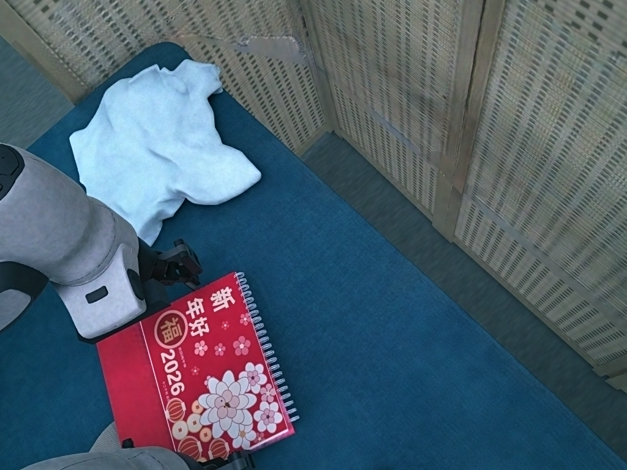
Which one is more distant from the lens: the white cloth located at (152,112) or the red desk calendar located at (221,406)?

white cloth

Please compute the straight-line distance between the point at (380,122) and the red desk calendar located at (221,406). Answer in centimetres. Digits only.

86

Tell me the distance between the point at (458,84) and the white cloth located at (152,112). Answer in centimetres. Digits only.

50

How far off is the point at (60,432) from the point at (464,243) (centimetres)? Digits only.

104

